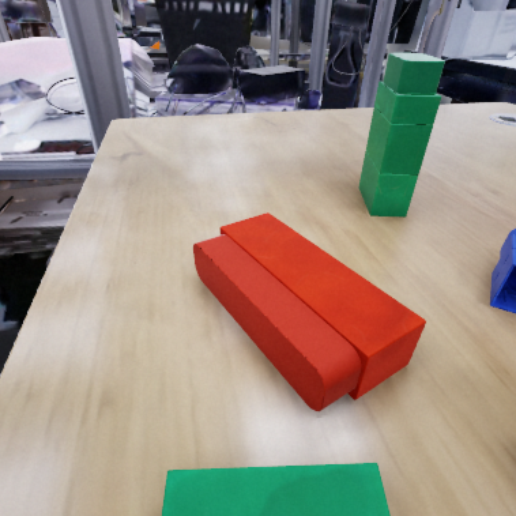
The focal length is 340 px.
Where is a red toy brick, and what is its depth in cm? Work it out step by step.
Location: (296, 278)
Edges: (254, 343), (346, 265)
Apparent size = sqrt((346 - 254)**2 + (343 - 265)**2) = 121 px
Real size ~ 6.5 cm
Distance from the camera = focal length * real size / apparent size = 340 * 6.5 / 121 = 18.3 cm
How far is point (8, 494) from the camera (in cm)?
12.7
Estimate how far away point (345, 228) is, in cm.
28.5
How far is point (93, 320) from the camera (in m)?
0.198
